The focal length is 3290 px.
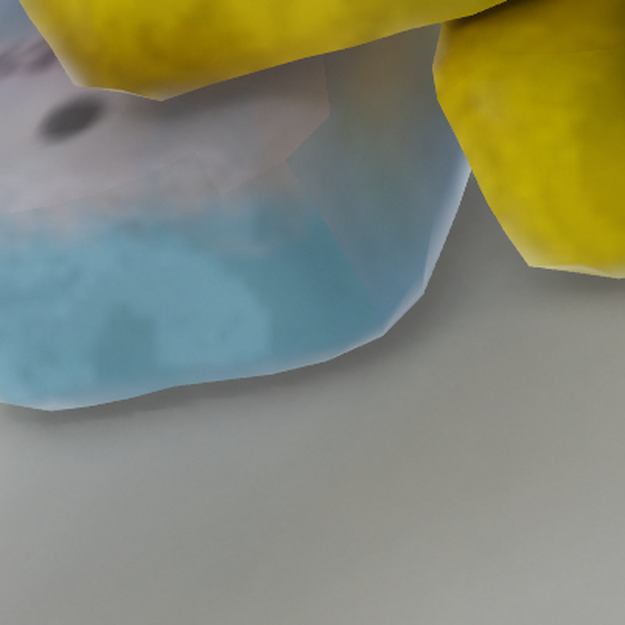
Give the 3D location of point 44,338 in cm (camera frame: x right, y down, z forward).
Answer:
(-5.1, 0.5, 63.0)

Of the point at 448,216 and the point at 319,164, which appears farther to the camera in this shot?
the point at 448,216

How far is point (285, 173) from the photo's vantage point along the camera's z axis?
58.8 cm

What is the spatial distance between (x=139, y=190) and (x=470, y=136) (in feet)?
0.20

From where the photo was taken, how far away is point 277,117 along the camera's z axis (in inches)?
23.27

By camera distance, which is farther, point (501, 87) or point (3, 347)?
point (3, 347)

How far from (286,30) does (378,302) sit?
0.06 metres

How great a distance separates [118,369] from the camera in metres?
0.63

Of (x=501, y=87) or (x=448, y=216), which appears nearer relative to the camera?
(x=501, y=87)

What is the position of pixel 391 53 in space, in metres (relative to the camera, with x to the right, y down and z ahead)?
(0.015, -0.049, 0.618)

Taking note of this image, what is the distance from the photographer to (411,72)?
24.55 inches

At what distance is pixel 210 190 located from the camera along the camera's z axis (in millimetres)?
593

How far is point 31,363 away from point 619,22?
5.67 inches

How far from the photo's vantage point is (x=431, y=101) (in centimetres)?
62.8

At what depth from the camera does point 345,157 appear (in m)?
0.60

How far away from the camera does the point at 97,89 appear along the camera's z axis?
622 mm

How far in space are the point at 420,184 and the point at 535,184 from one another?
0.05m

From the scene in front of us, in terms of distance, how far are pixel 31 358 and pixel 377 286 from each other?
0.07 meters

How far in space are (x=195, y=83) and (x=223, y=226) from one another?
27mm

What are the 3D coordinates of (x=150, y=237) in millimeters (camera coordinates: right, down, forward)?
(-30, -14, 602)

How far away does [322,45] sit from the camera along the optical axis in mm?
575
